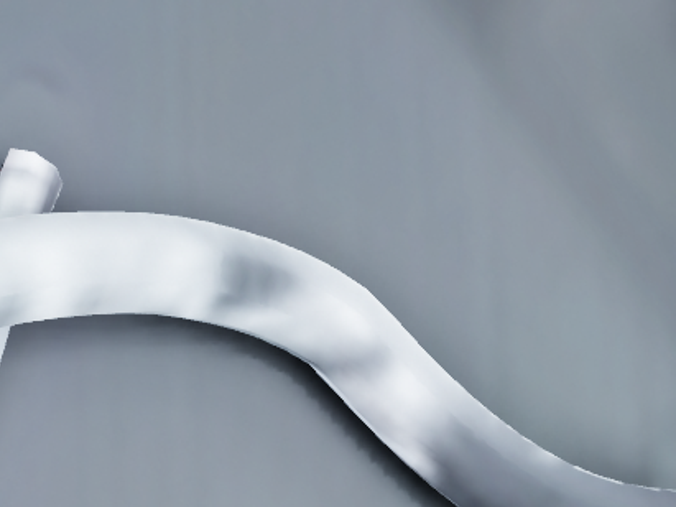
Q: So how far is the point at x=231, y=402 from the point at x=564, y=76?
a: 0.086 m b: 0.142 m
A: a
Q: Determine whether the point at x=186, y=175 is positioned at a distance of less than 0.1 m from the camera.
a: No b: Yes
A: a
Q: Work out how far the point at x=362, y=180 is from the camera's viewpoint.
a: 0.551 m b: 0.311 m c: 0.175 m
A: b
